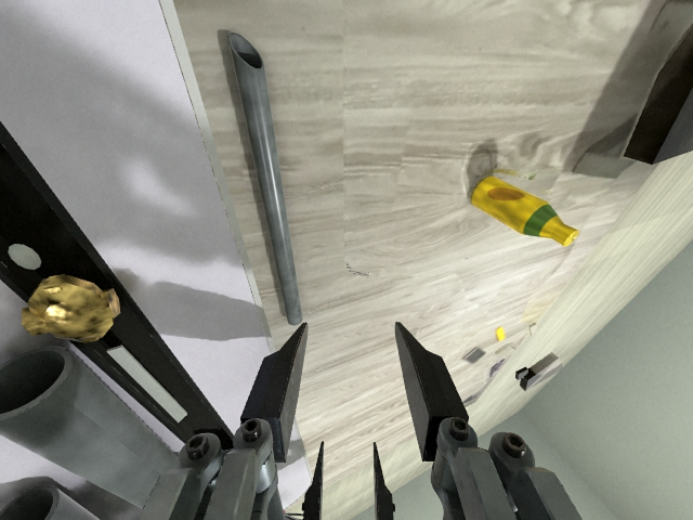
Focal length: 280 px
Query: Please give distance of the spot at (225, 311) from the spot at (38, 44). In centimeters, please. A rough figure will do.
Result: 8
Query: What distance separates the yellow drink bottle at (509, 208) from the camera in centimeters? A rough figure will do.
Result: 45
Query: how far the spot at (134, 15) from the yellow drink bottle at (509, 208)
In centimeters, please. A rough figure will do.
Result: 50
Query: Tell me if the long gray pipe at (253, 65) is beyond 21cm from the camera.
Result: Yes.
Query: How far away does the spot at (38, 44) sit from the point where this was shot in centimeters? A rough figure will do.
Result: 5
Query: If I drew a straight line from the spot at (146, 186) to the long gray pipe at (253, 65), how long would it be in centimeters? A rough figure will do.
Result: 25
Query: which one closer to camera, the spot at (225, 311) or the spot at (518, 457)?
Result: spot at (518, 457)
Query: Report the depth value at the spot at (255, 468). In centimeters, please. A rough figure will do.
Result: 7
